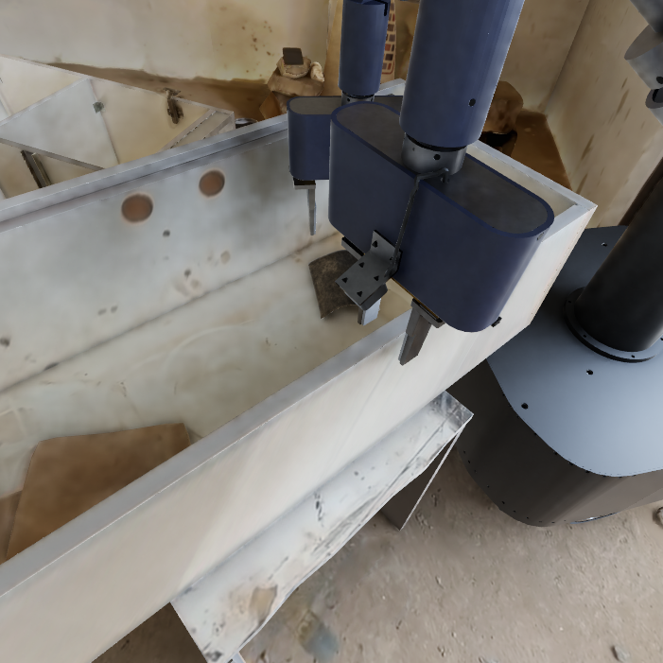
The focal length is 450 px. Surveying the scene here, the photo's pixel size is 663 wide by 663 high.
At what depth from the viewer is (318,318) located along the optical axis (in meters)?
0.688

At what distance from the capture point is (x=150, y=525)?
32.5 cm

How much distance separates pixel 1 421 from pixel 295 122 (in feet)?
1.663

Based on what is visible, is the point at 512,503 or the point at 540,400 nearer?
the point at 540,400

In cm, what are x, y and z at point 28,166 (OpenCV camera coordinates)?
(-80.6, -43.9, 119.9)

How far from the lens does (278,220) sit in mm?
704

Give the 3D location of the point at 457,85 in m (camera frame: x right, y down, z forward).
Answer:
(0.060, -0.118, 0.212)

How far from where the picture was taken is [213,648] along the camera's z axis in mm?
438

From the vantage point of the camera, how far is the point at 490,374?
82.9 cm

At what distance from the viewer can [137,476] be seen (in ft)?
1.672

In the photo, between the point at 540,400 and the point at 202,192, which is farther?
the point at 540,400

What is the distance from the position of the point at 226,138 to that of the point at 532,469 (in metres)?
0.733

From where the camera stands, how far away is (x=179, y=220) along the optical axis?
1.937 ft

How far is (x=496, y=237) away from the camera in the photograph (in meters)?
0.229

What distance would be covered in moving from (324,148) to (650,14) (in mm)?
365

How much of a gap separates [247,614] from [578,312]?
0.788 metres

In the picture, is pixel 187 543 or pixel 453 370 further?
pixel 453 370
